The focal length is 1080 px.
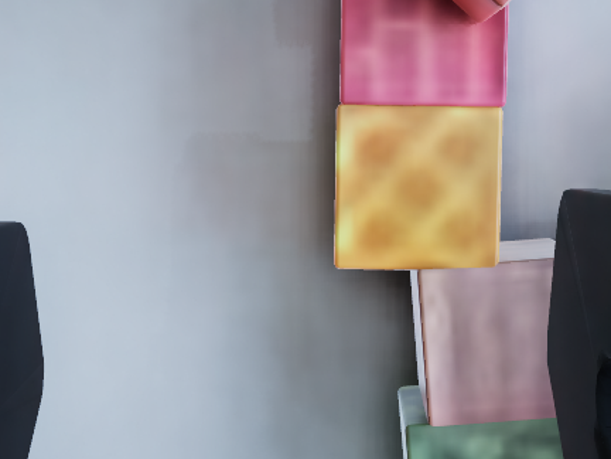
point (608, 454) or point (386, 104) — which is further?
point (386, 104)

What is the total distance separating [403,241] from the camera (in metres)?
0.13

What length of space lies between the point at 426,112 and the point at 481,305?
0.02 metres

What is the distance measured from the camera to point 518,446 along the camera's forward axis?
0.439 feet

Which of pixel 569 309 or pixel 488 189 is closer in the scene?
pixel 569 309

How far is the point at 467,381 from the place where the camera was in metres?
0.13

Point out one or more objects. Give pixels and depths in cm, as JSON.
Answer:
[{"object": "pink yellow block", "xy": [395, 88], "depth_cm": 13.0}]

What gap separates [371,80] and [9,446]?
6.8cm

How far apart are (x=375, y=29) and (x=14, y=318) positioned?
0.216 feet

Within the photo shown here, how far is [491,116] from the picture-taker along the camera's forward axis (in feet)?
0.43

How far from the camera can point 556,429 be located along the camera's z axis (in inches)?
5.25

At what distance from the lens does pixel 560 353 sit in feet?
0.26

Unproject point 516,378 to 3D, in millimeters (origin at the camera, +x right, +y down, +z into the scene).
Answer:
(26, 18, 133)

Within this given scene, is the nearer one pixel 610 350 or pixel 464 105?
pixel 610 350

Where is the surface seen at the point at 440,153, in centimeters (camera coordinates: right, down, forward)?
(1.6, -0.9, 13.1)

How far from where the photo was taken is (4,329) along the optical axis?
0.251 feet

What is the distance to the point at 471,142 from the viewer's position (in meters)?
0.13
